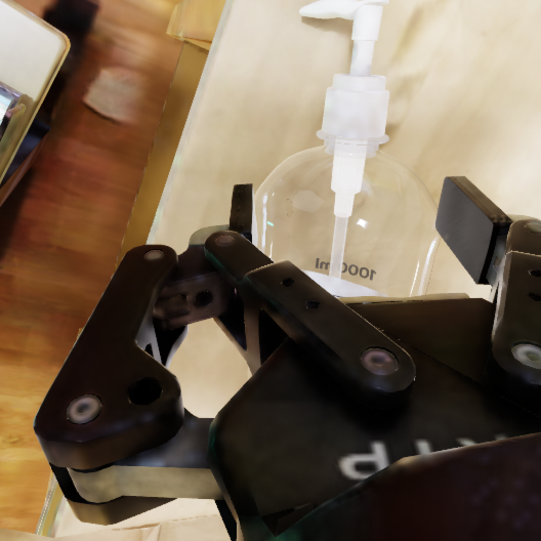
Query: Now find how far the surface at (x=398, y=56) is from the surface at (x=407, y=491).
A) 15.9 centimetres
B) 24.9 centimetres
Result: B)
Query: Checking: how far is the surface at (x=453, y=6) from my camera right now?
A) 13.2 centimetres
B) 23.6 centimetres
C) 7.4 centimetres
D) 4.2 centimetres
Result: B)
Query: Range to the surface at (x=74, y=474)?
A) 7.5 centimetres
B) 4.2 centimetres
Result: A)
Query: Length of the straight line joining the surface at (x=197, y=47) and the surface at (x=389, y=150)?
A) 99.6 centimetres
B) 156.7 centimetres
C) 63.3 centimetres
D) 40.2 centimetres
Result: C)
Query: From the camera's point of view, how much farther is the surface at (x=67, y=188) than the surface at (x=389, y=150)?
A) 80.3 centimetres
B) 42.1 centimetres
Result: A)
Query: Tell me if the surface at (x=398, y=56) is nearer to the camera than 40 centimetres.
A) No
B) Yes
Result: B)
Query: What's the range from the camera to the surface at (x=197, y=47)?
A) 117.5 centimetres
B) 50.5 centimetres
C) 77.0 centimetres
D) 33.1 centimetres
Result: C)
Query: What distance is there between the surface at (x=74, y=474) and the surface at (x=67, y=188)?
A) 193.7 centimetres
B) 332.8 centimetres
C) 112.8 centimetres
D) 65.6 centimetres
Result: C)
